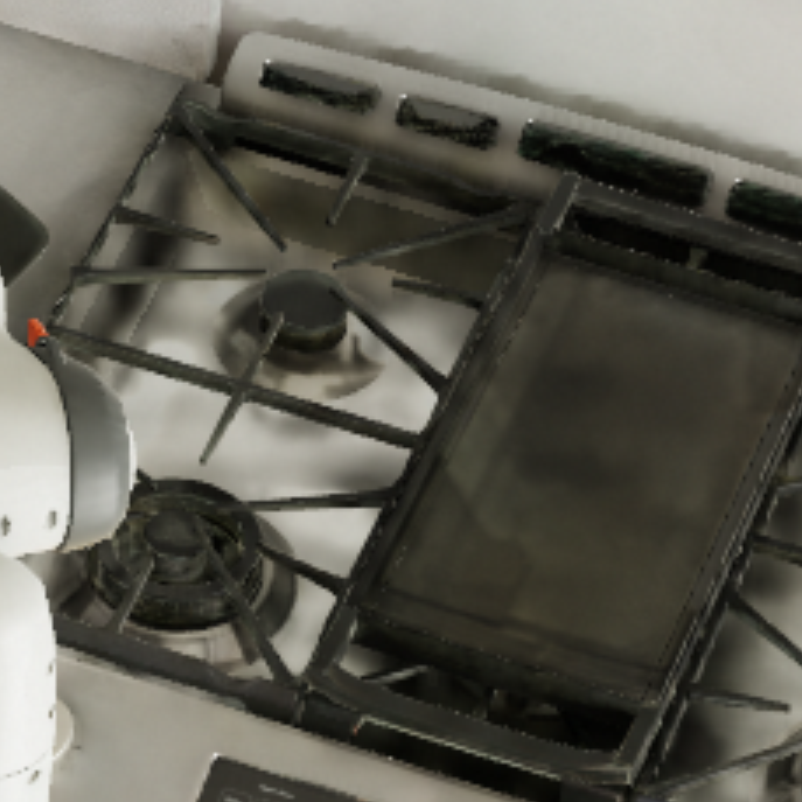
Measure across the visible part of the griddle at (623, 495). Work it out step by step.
Actual span ≈ 22.0 cm
Opposite edges: (441, 412), (738, 548)
Span in pixels = sqrt((738 - 441)^2 + (548 - 412)^2) = 327 px
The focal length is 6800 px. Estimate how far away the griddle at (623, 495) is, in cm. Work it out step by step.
Depth = focal length * actual span / span in pixels = 6800 * 22.0 / 327 = 457.5 cm
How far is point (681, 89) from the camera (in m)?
4.675
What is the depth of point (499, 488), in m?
4.448
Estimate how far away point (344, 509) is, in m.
4.562
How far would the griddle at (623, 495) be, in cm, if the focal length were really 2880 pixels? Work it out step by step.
Depth = focal length * actual span / span in pixels = 2880 * 22.0 / 327 = 193.8 cm
